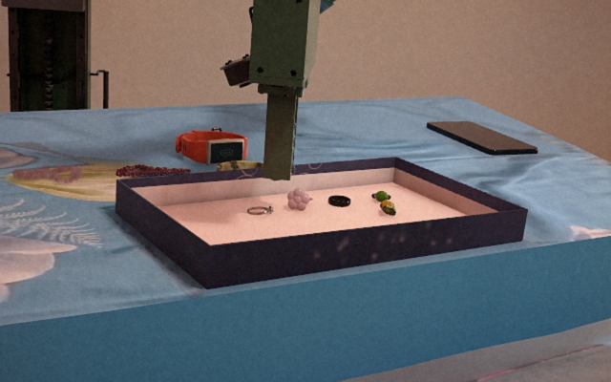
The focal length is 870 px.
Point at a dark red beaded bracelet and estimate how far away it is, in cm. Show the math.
Position in the image: (153, 171)
Opposite edges: (116, 170), (190, 170)
Size in the image = 190 − 116 = 74 px
True size ≈ 7.5 cm
Distance = focal length × true size / size in the image = 870 × 7.5 / 74 = 88.2 cm
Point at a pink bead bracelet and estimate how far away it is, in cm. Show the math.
Position in the image: (41, 173)
Opposite edges: (12, 174), (83, 174)
Size in the image = 83 − 12 = 71 px
True size ≈ 6.6 cm
Distance = focal length × true size / size in the image = 870 × 6.6 / 71 = 80.9 cm
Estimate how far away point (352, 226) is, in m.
0.76
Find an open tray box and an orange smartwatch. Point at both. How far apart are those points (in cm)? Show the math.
Open tray box: at (202, 217), depth ≈ 75.9 cm
Orange smartwatch: at (210, 147), depth ≈ 92.7 cm
Offset across the image ≈ 7.0 cm
Depth offset = 92.7 − 75.9 = 16.8 cm
Total distance = √(offset across the image² + depth offset²) = √(7.0² + 16.8²) = 18.2 cm
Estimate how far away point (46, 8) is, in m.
1.51
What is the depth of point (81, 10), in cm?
151.4
